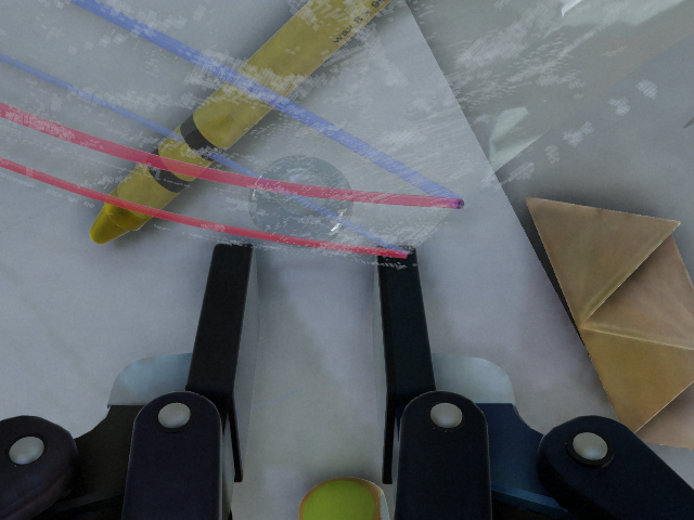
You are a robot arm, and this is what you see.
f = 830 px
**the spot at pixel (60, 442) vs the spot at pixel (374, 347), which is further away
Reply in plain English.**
The spot at pixel (374, 347) is deeper.

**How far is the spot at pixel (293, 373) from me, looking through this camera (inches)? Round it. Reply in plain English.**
About 7 in.

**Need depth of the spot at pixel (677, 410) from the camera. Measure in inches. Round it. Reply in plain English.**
Looks like 6 in.

